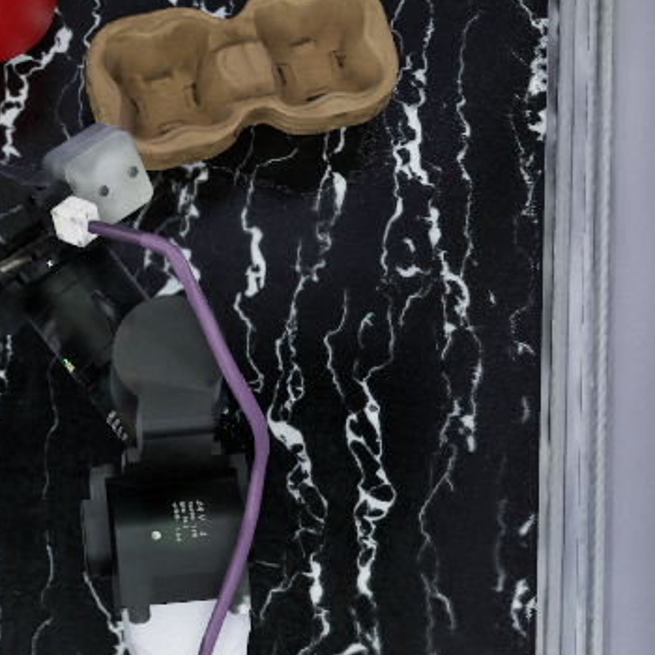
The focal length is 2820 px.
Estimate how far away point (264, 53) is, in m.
1.978
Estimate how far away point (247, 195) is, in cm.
201.6
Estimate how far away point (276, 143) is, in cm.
203.2
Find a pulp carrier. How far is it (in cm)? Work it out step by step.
Position in the image: (225, 62)
Edges: (95, 97), (388, 29)
Apparent span = √((388 − 95)² + (97 − 29)²) = 301 px
Actual span ≈ 21.5 cm
Distance from the camera = focal length × actual span / apparent span = 2820 × 21.5 / 301 = 201.4 cm
